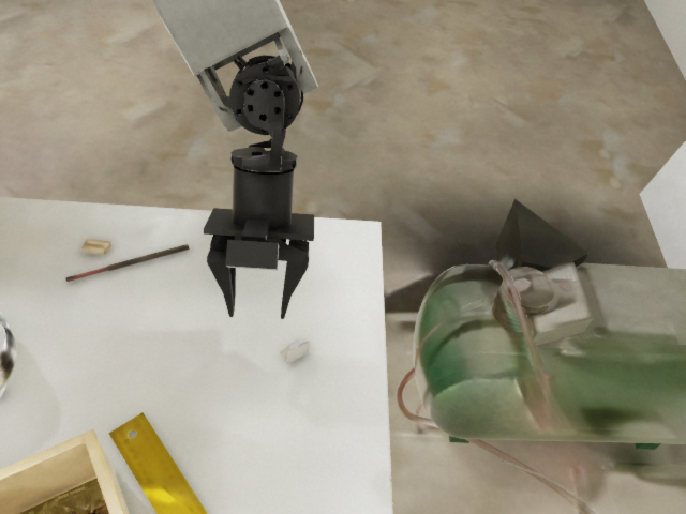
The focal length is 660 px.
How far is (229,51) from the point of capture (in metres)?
0.557

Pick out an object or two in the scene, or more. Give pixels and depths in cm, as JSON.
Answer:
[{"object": "small wooden offcut", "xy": [101, 246], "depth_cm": 82.4}, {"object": "small off-white block", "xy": [291, 350], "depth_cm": 74.0}, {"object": "pencil", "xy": [86, 274], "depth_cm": 80.3}, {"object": "try square", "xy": [155, 481], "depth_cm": 66.0}]

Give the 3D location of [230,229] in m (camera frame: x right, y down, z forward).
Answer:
(-0.103, -0.025, 0.611)

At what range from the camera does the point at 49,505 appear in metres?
0.619

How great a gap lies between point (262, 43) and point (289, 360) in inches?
13.62

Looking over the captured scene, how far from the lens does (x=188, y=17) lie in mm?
542

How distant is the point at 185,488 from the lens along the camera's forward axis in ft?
2.159

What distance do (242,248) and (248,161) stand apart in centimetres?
8.6

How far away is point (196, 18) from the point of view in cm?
54.3

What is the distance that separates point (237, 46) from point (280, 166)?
0.107 metres

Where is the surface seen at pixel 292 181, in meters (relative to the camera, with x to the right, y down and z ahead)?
(-0.048, -0.071, 0.622)

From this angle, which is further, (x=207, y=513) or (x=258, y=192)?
(x=207, y=513)

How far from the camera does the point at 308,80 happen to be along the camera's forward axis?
1.917 feet

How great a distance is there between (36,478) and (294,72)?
426 millimetres

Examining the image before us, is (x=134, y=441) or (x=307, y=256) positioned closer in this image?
(x=307, y=256)

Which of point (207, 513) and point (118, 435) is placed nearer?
point (207, 513)

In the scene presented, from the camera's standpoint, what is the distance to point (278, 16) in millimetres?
550

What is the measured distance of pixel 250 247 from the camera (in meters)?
0.549
